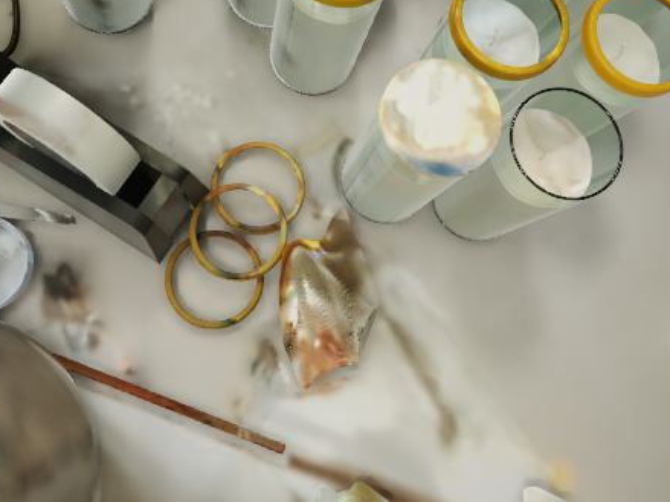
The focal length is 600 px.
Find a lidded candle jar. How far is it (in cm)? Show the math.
Location: (417, 125)
Edge pixels: (383, 94), (448, 186)
Span in the image = sqrt((448 - 383)**2 + (186 - 94)**2) = 113 px
Actual span ~ 7.0 cm
Distance from the camera = focal length * actual span / span in the image = 600 * 7.0 / 113 = 37.2 cm
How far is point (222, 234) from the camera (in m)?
0.452
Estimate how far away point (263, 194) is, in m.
0.452
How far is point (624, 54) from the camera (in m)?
0.404
